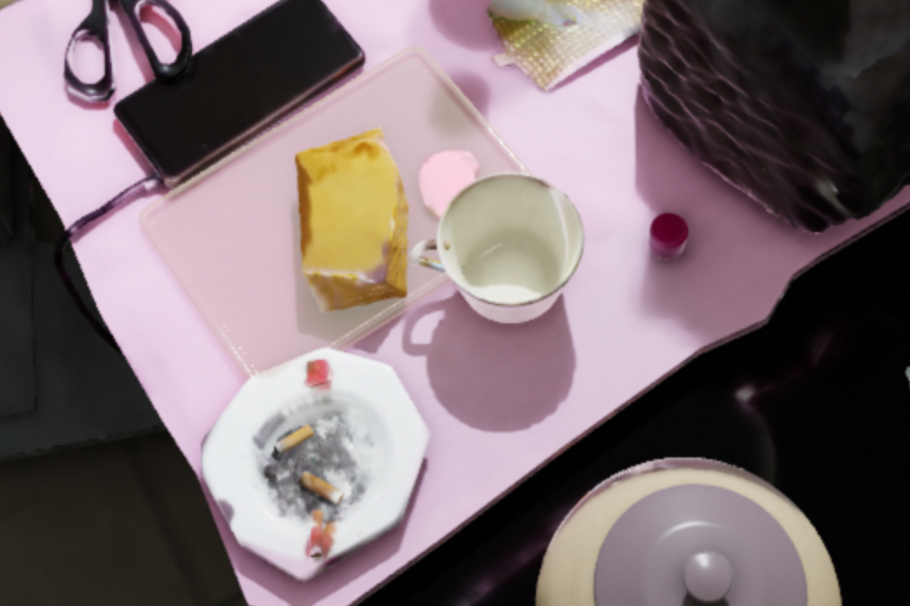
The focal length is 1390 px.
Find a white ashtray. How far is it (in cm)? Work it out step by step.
Pixel: (383, 470)
Edge pixels: (222, 513), (410, 400)
Apparent size = √((410 - 222)² + (513 - 400)²) = 219 px
True size ≈ 13.1 cm
Distance = focal length · true size / apparent size = 1390 · 13.1 / 219 = 83.1 cm
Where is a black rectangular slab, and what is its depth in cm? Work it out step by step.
Pixel: (266, 65)
Edge pixels: (139, 149), (340, 23)
Apparent size = √((340 - 139)² + (149 - 23)²) = 237 px
True size ≈ 16.5 cm
Distance = focal length · true size / apparent size = 1390 · 16.5 / 237 = 96.8 cm
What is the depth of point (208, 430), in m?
0.86
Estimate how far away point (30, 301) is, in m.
1.64
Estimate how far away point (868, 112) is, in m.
0.83
